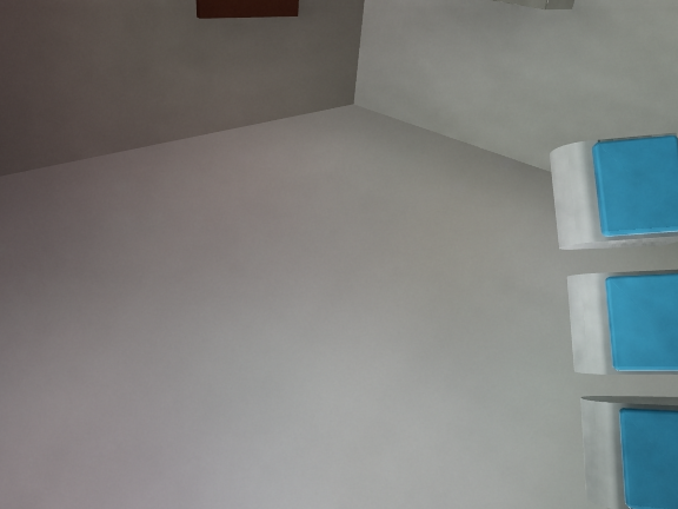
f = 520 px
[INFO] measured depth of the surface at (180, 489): 1.44 meters
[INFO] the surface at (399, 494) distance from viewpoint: 1.48 meters
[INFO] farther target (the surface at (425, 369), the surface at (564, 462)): the surface at (425, 369)
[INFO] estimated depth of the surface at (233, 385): 1.78 meters
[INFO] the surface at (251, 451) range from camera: 1.56 meters
